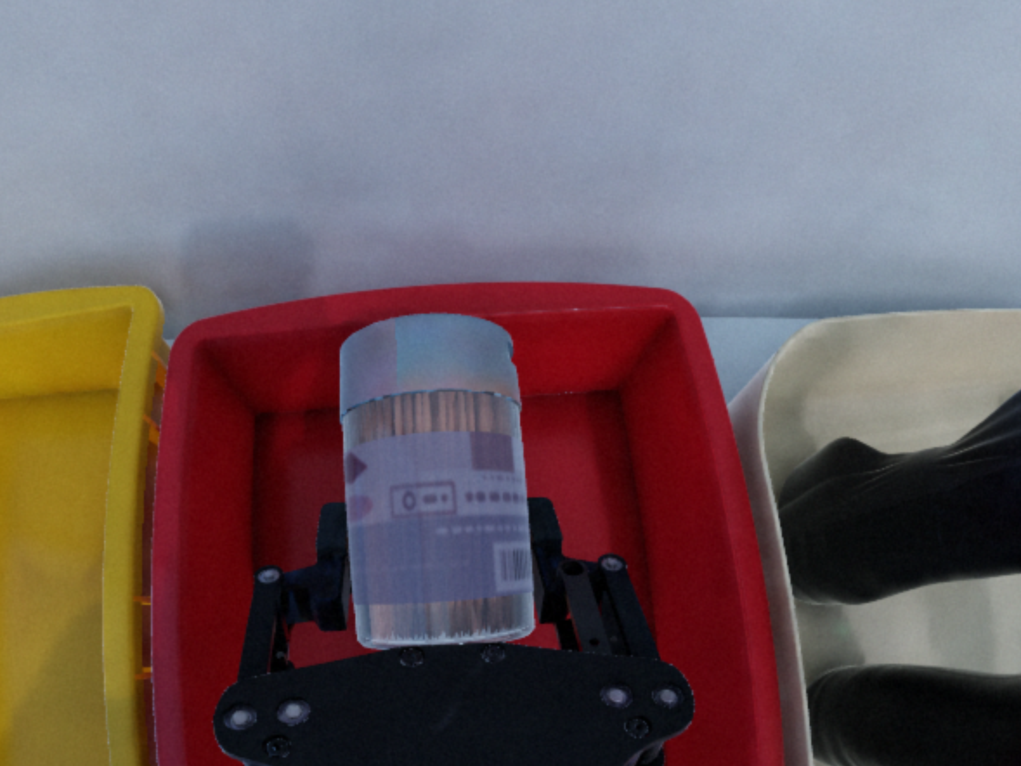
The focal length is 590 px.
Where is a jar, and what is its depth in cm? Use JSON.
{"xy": [434, 551], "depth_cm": 13.0}
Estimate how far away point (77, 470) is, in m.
0.233
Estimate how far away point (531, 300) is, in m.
0.190
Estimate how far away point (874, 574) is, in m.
0.163
